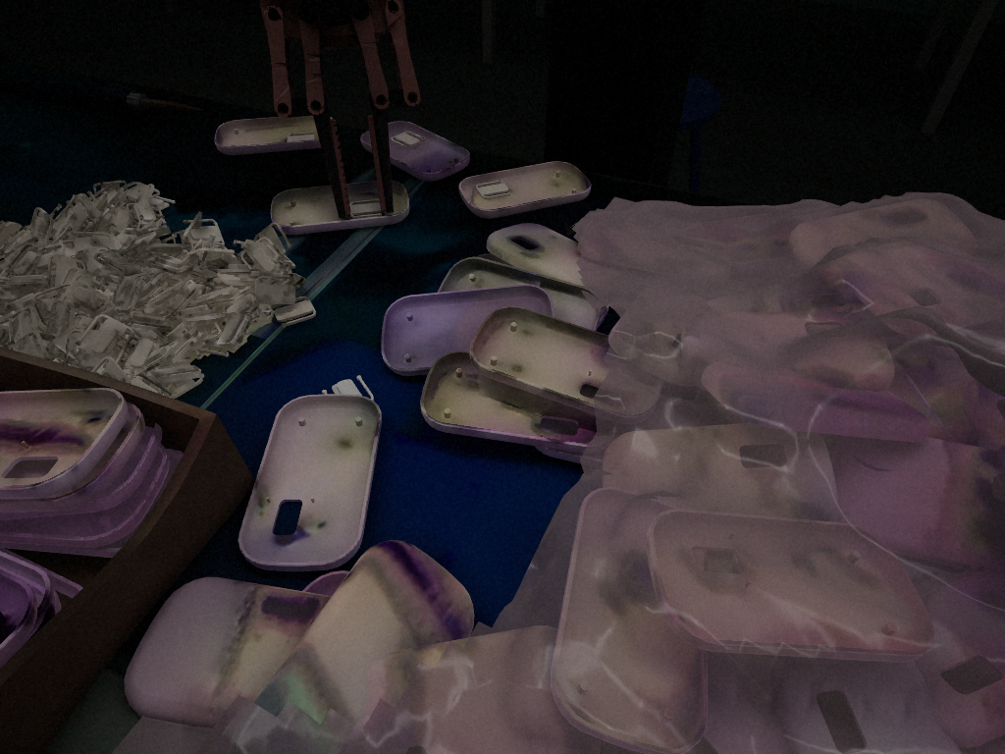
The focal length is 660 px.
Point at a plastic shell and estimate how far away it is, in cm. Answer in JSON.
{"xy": [30, 429], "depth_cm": 23.5}
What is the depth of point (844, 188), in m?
1.945
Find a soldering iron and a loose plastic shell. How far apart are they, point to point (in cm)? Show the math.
Soldering iron: at (127, 104), depth ≈ 52.3 cm
Loose plastic shell: at (339, 449), depth ≈ 29.3 cm
Gap across the image ≈ 33.5 cm
Depth gap = 52.3 − 29.3 = 23.0 cm
Distance = √(gap across the image² + depth gap²) = √(33.5² + 23.0²) = 40.6 cm
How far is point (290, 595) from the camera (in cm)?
22.9
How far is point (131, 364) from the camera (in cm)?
31.6
